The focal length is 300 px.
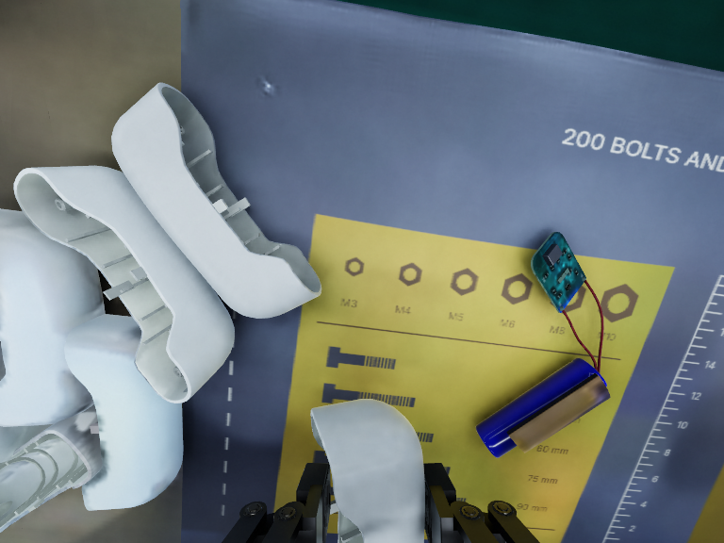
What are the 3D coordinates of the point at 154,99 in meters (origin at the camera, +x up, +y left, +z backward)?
(0.058, 0.070, -0.102)

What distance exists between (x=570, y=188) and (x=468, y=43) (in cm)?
8.0

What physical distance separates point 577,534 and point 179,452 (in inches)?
9.85

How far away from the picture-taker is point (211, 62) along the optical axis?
0.415 feet

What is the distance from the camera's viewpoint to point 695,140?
14.2cm

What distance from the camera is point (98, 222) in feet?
0.425

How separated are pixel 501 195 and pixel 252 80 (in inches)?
4.79

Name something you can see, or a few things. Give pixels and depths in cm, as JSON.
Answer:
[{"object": "white casing", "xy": [396, 506], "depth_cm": 8.8}, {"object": "blue battery", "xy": [568, 388], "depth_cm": 15.2}]

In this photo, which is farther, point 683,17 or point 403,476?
point 683,17

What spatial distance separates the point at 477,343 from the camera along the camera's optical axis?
0.162m

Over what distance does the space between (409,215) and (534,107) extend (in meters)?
0.072

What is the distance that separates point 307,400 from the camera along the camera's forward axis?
0.546ft

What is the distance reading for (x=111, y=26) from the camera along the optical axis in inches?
4.82

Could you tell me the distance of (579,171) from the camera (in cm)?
14.3

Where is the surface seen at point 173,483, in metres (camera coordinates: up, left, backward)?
(-0.123, 0.109, -0.177)

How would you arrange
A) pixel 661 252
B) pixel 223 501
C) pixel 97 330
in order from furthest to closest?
pixel 223 501 → pixel 661 252 → pixel 97 330

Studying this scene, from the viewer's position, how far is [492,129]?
13.7 centimetres

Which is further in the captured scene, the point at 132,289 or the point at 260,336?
the point at 260,336
